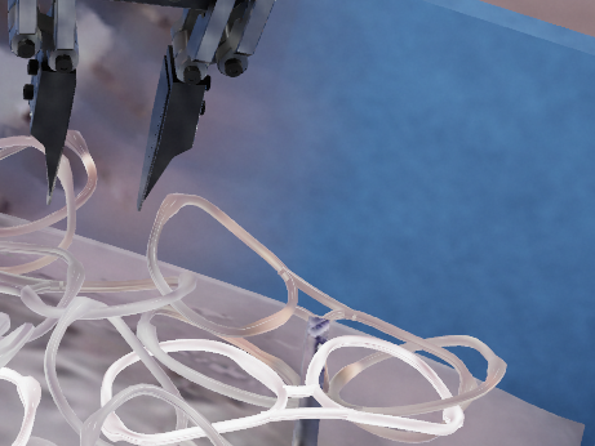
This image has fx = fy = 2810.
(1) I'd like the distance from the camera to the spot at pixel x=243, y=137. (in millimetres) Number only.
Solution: 1136
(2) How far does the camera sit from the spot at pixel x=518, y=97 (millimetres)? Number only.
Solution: 1095
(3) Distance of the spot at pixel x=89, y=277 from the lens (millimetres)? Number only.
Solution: 1113
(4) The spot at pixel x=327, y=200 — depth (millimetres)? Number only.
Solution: 1142
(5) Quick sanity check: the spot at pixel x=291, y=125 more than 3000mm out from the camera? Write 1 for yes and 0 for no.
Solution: 0
